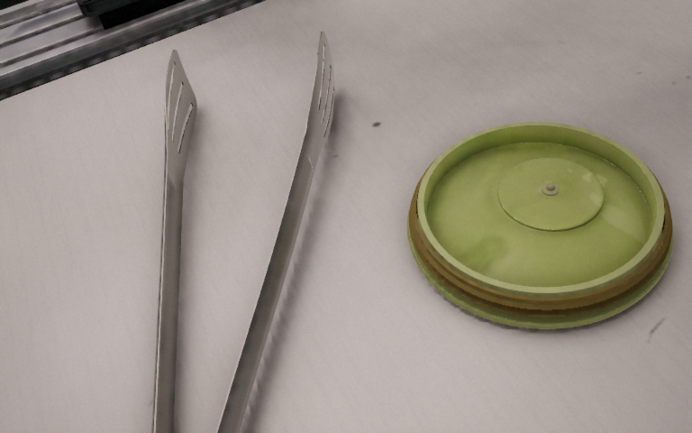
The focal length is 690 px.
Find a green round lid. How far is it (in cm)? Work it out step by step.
Position in the image: (595, 205)
Edges: (407, 225), (673, 225)
Size in the image = 673 − 407 = 266 px
Actual size ≈ 10.9 cm
Distance = focal length × actual size / size in the image = 690 × 10.9 / 266 = 28.3 cm
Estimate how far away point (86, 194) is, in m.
0.374
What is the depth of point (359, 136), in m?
0.373
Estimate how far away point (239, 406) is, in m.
0.251
